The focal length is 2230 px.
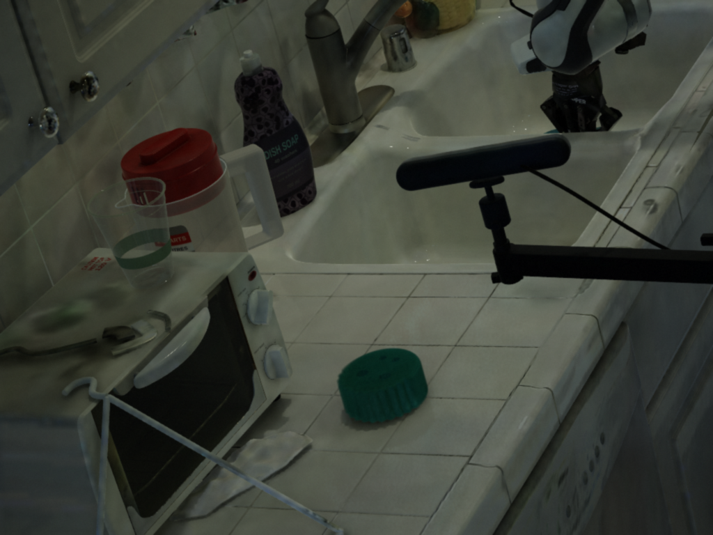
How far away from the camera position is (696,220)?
118.02 inches

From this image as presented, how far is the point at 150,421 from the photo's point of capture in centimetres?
233.3

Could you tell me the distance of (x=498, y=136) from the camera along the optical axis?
3.218 meters

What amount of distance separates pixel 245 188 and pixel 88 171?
1.266ft

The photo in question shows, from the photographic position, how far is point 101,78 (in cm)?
229.8

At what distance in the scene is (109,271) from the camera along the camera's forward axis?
261.0cm

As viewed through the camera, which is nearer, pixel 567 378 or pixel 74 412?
pixel 74 412

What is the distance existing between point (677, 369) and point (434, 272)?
357 millimetres

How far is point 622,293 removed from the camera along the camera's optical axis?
2.728 meters

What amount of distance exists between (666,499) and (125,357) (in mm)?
837

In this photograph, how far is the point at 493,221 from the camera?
222.6cm

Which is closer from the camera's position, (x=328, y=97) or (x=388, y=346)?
(x=388, y=346)

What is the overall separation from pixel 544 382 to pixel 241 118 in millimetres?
790

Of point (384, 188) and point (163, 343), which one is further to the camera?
point (384, 188)

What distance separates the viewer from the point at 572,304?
2686mm

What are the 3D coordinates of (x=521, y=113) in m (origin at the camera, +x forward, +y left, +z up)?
(3.620, -0.268, 0.249)

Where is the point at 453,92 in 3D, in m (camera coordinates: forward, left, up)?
(3.475, -0.151, 0.273)
